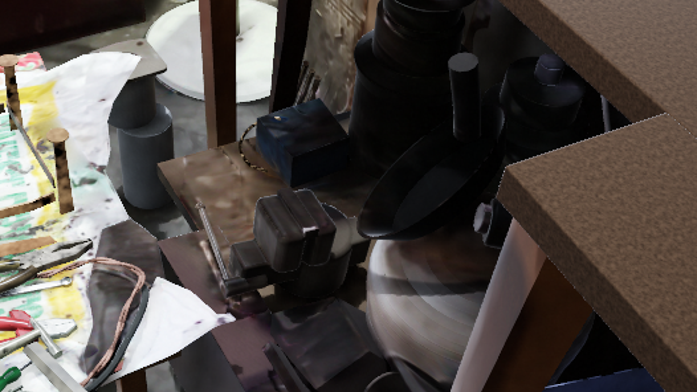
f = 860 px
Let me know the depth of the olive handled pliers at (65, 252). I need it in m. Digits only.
1.169
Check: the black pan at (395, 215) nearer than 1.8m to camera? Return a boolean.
true
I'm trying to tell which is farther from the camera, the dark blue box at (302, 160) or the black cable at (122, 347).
dark blue box
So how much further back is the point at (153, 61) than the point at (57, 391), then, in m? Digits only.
0.500
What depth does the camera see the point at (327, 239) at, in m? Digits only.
1.173
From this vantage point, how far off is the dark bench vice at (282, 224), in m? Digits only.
1.148
